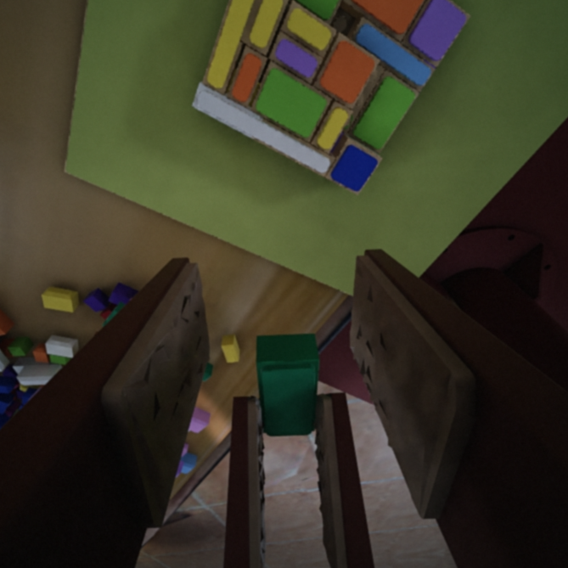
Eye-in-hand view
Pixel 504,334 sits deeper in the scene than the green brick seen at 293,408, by 12 in.
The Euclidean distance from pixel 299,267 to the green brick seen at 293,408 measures 4 in.
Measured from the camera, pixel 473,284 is 18 in away.
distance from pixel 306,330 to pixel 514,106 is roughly 6 in
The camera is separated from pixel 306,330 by 9 in.
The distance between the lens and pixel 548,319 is 15 in.
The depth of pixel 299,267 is 7 in.
